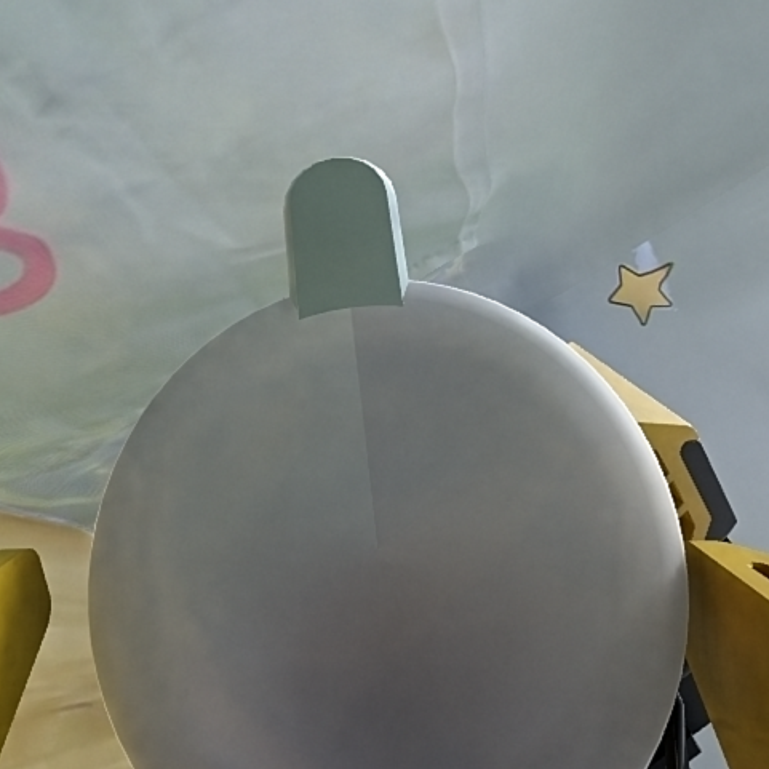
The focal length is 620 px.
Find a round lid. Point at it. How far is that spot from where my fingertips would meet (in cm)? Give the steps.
Where the fingertips would meet: at (350, 573), depth ≈ 9.3 cm
Round lid: at (488, 582), depth ≈ 8.4 cm
Forward = object depth - fingertip depth = 8.4 - 9.3 = -0.9 cm
Right of the fingertips ≈ 1.9 cm
Down from the fingertips ≈ -0.2 cm
Distance = sqrt(forward^2 + right^2 + down^2) = sqrt((-0.9)^2 + 1.9^2 + (-0.2)^2) = 2.1 cm
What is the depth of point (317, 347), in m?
0.096
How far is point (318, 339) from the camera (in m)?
0.097
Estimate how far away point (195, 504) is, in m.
0.090
